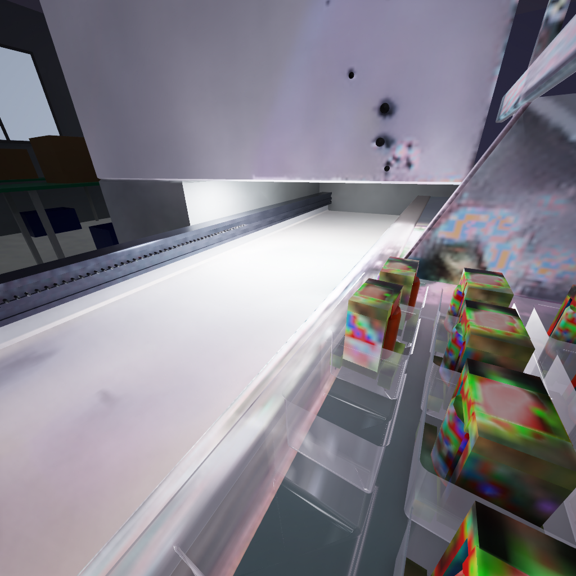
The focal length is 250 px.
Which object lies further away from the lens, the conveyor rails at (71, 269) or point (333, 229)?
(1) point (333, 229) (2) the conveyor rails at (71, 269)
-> (1)
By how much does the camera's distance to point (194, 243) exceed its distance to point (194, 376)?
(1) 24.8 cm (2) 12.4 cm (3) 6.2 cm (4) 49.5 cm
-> (1)
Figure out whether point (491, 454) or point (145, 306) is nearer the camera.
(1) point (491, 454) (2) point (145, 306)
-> (1)
